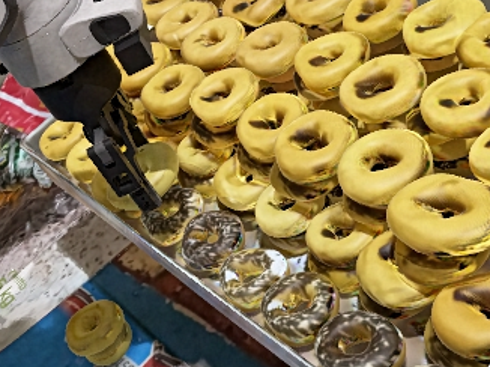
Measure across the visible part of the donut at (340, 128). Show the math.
Physical span ≈ 7.8 cm
Opposite edges: (285, 175), (344, 117)
Span in the image = √((344 - 285)² + (175 - 117)²) = 83 px
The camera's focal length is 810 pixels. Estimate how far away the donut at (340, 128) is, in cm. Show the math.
Depth = focal length × physical span / span in the image = 810 × 7.8 / 83 = 76.1 cm
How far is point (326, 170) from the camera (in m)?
0.712
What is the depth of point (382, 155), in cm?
69.4
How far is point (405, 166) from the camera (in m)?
0.669
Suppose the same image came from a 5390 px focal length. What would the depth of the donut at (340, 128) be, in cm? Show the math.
Depth = focal length × physical span / span in the image = 5390 × 7.8 / 83 = 506.5 cm
